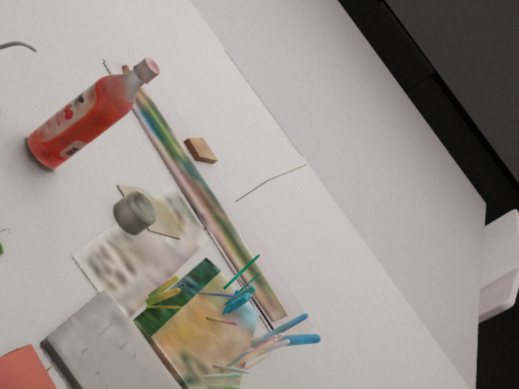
Operator: how wide would u say the red-pink bottle at x=105, y=104 is
Use cm. A rough figure will do. Answer in JSON.
Robot: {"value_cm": 6}
Operator: What is the Euclidean distance between the red-pink bottle at x=105, y=104 and the whitish sheet at x=143, y=261 in cm? A rough figure will do. Answer in JSON.
Robot: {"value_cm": 27}
Operator: Guess the length of the red-pink bottle at x=105, y=104. Use cm. A rough figure will do. Answer in JSON.
Robot: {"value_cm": 19}
